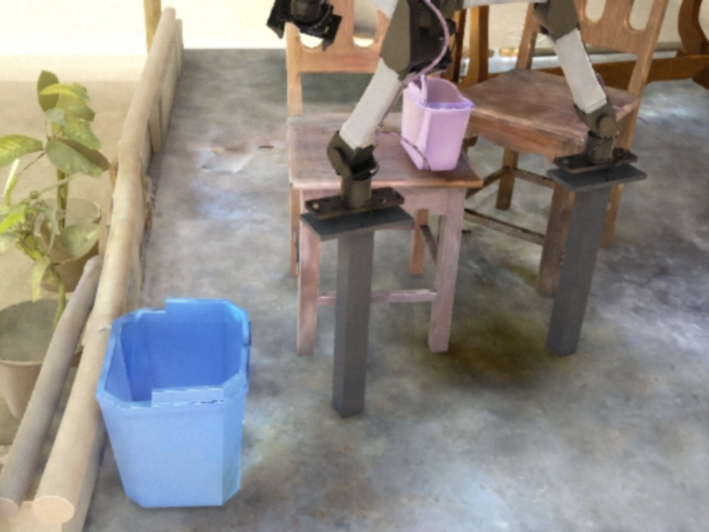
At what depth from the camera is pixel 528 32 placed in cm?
261.6

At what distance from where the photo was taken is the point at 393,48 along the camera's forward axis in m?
1.47

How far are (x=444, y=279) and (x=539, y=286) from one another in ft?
1.60

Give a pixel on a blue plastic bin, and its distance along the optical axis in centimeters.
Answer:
(173,367), 187.6 centimeters

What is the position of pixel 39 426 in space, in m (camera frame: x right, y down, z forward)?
(-0.583, 0.297, 1.558)

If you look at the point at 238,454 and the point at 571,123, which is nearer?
the point at 238,454

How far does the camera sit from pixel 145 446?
160.0 cm

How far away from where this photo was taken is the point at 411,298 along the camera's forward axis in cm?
211.0

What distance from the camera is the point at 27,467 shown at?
148.1 cm

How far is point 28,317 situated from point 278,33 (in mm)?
1143

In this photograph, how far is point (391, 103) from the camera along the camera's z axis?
1.56 meters

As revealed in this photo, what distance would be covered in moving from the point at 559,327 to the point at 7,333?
4.829 feet

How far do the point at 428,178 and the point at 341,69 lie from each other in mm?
464

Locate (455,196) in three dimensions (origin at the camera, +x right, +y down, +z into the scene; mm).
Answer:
(234, -162, 1973)

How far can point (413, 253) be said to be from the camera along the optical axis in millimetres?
2481

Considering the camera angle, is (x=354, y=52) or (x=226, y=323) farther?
(x=354, y=52)

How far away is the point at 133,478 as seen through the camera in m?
1.66

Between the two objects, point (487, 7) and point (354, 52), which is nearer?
point (354, 52)
